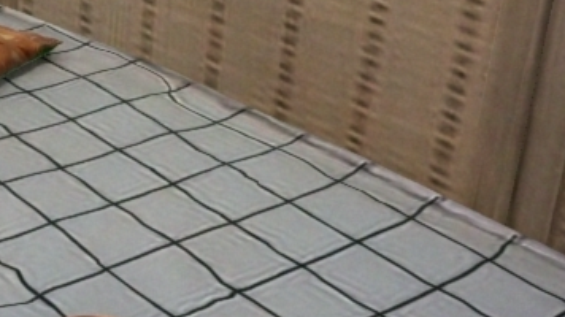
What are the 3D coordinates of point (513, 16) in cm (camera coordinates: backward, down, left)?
(-70.7, -8.8, -14.2)

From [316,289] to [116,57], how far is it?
27.7 cm

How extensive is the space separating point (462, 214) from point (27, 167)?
0.732 ft

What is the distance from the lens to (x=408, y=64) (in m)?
0.758

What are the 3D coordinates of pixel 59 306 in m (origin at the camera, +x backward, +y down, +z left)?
(-0.465, 0.062, 0.093)

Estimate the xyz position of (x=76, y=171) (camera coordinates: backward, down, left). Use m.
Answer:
(-0.575, 0.007, 0.107)

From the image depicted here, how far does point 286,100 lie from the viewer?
32.24 inches

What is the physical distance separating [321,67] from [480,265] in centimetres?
29.4

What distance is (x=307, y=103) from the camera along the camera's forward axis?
810mm

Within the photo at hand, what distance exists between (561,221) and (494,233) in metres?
0.200

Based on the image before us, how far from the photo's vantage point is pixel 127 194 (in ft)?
1.836

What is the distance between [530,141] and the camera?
729mm

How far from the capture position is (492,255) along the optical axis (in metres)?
0.539

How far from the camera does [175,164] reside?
592 millimetres

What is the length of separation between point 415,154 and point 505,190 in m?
0.065

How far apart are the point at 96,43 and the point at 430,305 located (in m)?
0.334

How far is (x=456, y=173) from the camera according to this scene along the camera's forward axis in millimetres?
765

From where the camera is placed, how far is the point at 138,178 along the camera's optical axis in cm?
57.5
